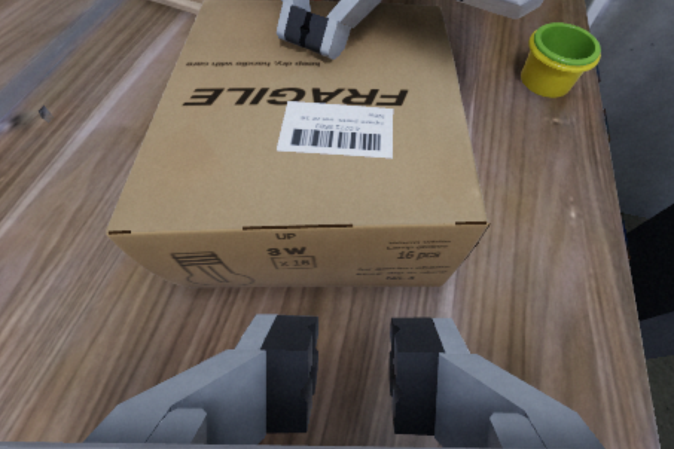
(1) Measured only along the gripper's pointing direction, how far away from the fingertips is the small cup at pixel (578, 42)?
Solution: Approximately 21.6 cm.
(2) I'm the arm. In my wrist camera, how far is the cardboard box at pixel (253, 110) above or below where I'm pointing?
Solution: 6.4 cm up.
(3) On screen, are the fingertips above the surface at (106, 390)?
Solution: Yes.
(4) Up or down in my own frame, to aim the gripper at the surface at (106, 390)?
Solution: Down.
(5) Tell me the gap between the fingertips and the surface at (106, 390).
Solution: Approximately 17.2 cm.
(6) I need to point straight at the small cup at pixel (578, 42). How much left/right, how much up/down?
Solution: 17.9 cm to the right, then 13.1 cm up.
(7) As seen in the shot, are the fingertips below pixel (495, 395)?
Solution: No.
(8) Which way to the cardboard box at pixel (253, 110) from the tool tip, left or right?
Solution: Left.
